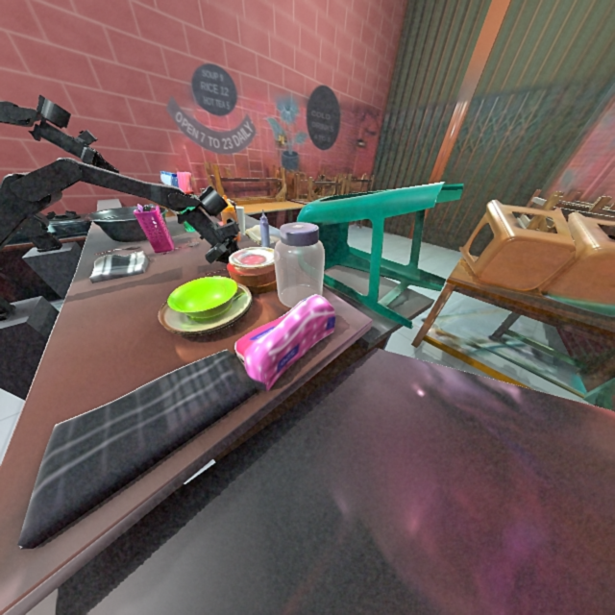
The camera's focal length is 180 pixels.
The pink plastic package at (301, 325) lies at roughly 33.1cm from the camera.
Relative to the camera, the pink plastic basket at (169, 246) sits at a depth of 79.2cm.
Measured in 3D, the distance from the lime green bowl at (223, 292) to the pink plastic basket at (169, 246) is 52.8cm.
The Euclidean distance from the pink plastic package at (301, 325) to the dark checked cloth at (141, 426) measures 26.7cm.
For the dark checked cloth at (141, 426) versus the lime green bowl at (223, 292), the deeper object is the lime green bowl.
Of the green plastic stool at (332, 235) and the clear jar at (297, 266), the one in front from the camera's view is the clear jar.
